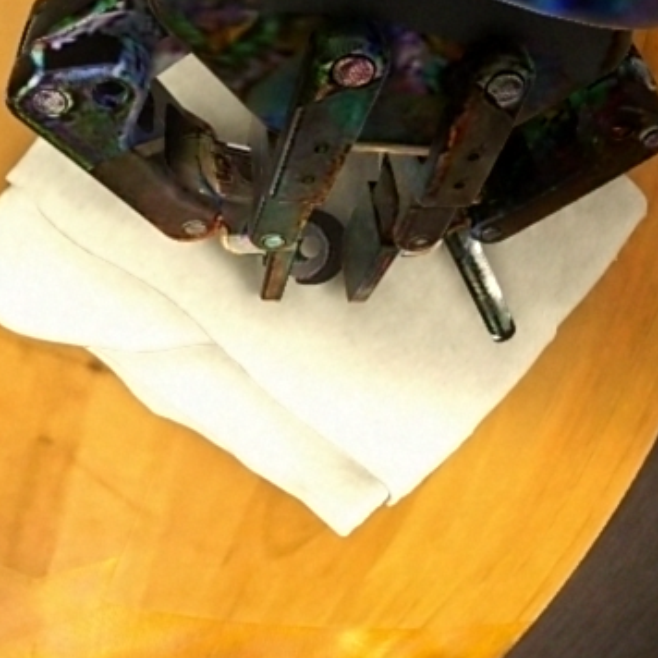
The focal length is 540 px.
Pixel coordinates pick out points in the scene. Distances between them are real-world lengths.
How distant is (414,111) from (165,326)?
10.8cm

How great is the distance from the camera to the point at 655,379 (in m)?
0.259

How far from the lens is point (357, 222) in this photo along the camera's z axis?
0.510 ft

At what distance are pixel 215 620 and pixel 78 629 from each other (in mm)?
75

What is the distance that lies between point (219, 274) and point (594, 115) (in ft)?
0.383

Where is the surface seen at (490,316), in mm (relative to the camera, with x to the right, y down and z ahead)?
(58, -4, 188)

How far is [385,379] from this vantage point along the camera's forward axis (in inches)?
7.53

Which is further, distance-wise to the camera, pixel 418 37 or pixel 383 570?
pixel 383 570

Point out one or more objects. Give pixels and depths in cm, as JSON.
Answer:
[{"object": "pen", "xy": [501, 315], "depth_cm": 18.6}]

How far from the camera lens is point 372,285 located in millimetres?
157

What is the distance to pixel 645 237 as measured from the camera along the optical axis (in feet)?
0.757

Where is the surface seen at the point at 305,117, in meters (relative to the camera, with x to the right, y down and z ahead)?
(-0.002, -0.032, 0.079)

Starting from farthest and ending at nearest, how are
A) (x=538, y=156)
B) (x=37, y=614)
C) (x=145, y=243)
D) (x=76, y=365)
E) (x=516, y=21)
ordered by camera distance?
1. (x=37, y=614)
2. (x=76, y=365)
3. (x=145, y=243)
4. (x=538, y=156)
5. (x=516, y=21)

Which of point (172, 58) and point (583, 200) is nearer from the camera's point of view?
point (172, 58)

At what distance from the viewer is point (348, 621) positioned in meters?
0.266

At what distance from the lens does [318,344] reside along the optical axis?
0.183m

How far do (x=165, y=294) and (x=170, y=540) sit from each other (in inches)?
5.00

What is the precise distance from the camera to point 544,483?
0.262 meters
